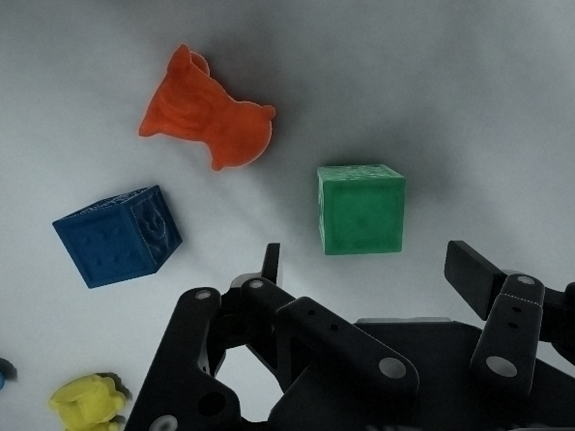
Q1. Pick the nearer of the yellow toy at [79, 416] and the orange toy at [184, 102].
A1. orange toy

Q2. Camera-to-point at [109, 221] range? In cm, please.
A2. 21.4

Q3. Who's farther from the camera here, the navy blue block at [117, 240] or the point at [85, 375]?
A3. point at [85, 375]

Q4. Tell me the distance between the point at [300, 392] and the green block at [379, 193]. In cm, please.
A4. 15.1

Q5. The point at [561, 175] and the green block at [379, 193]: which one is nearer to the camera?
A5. green block at [379, 193]

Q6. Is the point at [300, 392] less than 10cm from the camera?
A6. yes

